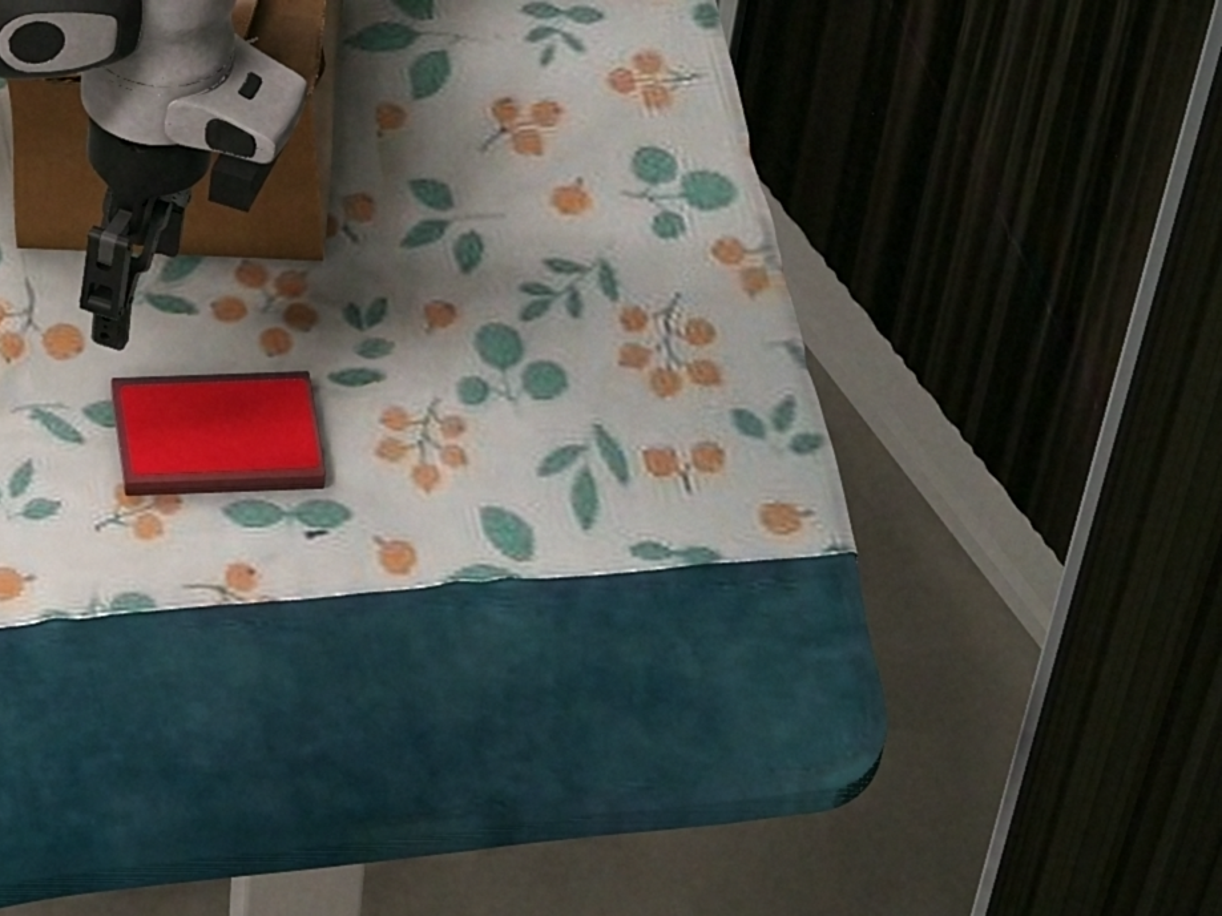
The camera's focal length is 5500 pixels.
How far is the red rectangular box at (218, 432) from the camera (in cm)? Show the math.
Actual size ≈ 12.8 cm
Opposite edges: (117, 437), (318, 429)
Size in pixels = √((318 - 117)² + (437 - 429)²) = 201 px
Depth = focal length × actual size / size in pixels = 5500 × 12.8 / 201 = 350.2 cm
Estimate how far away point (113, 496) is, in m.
3.46
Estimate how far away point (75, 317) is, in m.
3.54
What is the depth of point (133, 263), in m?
3.30
